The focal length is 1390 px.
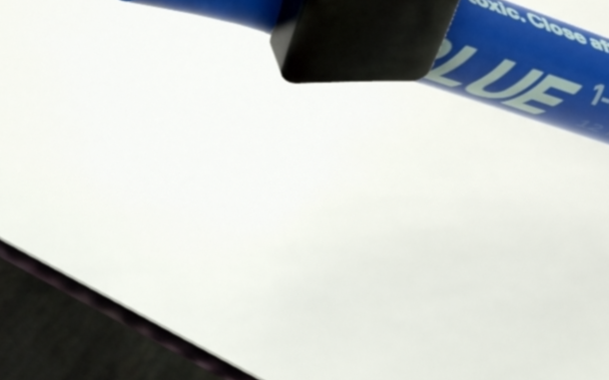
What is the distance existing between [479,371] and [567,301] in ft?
0.080

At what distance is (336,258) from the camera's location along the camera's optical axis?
0.261 m

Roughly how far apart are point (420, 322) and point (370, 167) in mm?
39

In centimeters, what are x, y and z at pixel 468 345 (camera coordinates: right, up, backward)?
(2.9, -2.8, -24.9)

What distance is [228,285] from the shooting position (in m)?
0.255

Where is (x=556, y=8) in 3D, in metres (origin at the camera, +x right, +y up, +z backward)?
(0.057, 0.041, -0.315)

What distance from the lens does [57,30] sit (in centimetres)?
29.9

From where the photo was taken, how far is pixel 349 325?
0.822 ft

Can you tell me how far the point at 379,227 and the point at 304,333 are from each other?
0.097 ft

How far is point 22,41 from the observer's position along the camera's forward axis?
0.971 feet

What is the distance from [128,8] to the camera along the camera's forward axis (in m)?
0.305

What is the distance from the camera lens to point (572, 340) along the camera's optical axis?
252 millimetres

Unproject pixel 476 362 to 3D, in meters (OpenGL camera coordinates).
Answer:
(0.031, -0.031, -0.247)

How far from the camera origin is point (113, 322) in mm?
1023

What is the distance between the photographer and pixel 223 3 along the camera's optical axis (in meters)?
0.182

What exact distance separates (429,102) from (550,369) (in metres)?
0.069

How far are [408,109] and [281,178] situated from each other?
0.111 ft
